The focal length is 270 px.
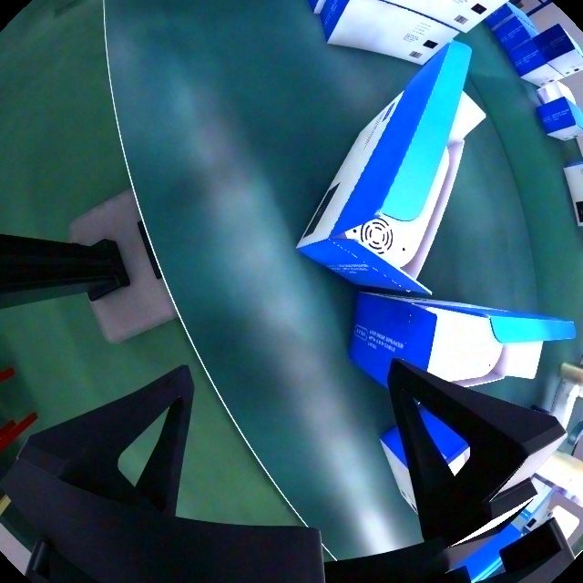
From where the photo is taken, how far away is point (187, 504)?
1046 mm

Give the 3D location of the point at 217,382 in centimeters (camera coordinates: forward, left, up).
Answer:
(28.6, 8.4, -10.3)

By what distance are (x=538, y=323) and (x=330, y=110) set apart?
322mm

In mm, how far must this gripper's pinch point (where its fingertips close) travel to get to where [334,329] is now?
203

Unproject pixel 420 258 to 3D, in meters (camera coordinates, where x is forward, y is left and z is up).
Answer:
(0.212, -0.111, 0.029)

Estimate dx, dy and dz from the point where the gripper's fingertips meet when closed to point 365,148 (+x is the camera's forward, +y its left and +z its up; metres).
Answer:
(0.108, -0.070, 0.170)

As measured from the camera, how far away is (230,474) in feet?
3.540

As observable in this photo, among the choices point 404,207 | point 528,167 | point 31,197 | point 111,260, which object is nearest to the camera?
point 404,207

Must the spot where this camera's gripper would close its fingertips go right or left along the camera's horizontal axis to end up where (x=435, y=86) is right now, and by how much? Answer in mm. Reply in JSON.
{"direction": "right", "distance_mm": 86}

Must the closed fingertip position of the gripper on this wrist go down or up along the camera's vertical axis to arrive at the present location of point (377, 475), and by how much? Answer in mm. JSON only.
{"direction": "down", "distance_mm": 260}

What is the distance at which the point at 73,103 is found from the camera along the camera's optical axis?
30.13 inches

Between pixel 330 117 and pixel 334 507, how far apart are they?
0.578 m

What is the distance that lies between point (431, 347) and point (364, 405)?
0.647 ft

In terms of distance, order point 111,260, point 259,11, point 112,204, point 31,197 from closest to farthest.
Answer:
1. point 259,11
2. point 111,260
3. point 112,204
4. point 31,197

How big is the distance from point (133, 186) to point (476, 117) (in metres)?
0.362

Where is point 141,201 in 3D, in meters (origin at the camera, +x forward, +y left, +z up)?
(0.252, 0.164, 0.098)

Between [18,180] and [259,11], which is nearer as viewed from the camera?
[259,11]

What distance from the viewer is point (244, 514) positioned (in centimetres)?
111.6

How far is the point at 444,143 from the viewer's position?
104mm

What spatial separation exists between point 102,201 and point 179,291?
96.4 centimetres

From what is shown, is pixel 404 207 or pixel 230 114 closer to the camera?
pixel 404 207

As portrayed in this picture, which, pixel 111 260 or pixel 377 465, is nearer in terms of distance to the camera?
pixel 377 465

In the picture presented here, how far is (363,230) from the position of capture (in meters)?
0.205

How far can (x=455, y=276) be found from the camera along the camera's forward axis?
1.121ft

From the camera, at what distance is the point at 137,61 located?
225 mm

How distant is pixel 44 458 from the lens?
3.2 cm

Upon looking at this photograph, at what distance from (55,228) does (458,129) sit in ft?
4.450
